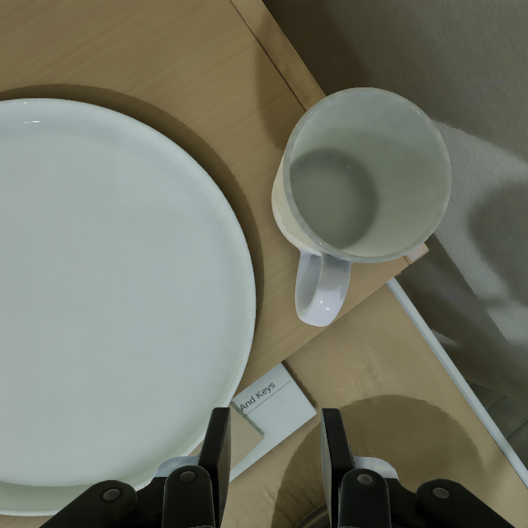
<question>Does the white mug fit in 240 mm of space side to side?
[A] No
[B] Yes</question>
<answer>[B]</answer>
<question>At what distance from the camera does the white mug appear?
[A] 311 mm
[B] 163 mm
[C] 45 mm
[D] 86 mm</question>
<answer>[A]</answer>
